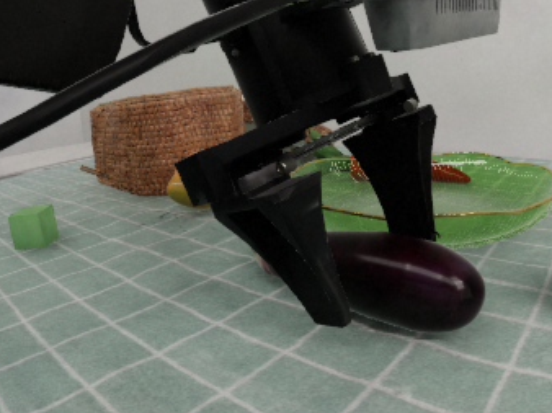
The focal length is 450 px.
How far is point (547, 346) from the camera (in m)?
0.170
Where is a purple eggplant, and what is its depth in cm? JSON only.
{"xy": [428, 299], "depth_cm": 18.0}
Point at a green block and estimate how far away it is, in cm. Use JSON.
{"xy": [30, 224], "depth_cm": 36.6}
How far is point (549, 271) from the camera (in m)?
0.245
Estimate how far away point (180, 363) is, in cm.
19.6
